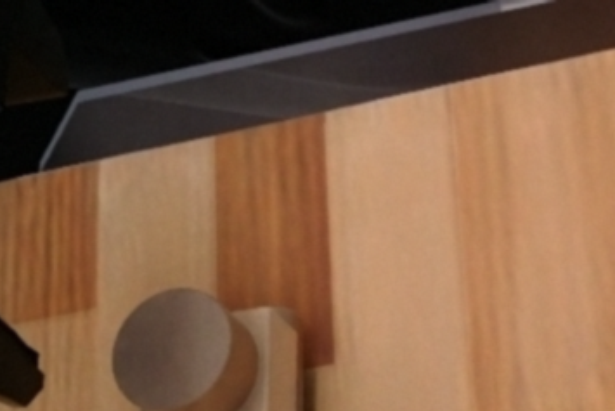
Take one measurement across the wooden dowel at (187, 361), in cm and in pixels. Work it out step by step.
Actual span ≈ 3.0 cm
Edge pixels: (128, 317), (243, 404)
Span in the image = sqrt((243 - 128)^2 + (404 - 317)^2) = 144 px
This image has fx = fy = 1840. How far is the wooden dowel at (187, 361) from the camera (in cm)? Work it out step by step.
Distance = focal length * actual span / span in the image = 1840 * 3.0 / 144 = 38.3 cm
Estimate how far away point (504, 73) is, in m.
0.429
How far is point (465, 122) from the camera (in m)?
0.427
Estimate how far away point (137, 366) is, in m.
0.377
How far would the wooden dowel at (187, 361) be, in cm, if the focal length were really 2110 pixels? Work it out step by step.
Distance = focal length * actual span / span in the image = 2110 * 3.0 / 144 = 44.0 cm
